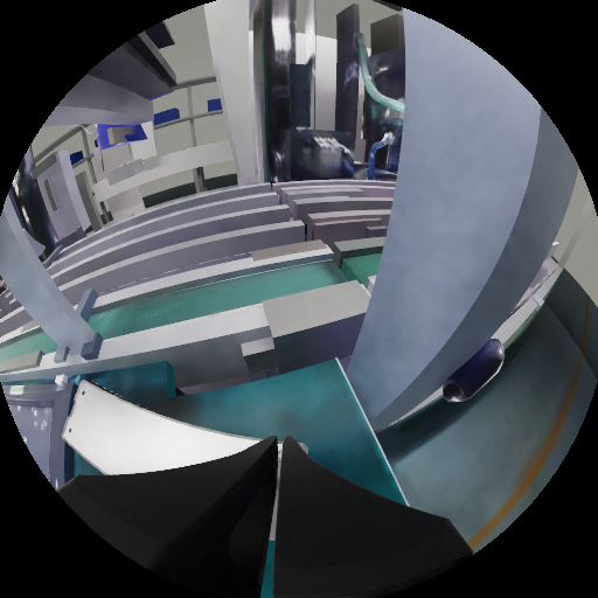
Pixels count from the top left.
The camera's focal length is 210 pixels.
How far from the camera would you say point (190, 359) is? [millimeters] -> 150 mm.
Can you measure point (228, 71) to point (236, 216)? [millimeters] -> 401 mm.
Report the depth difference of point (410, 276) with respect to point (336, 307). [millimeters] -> -93 mm.
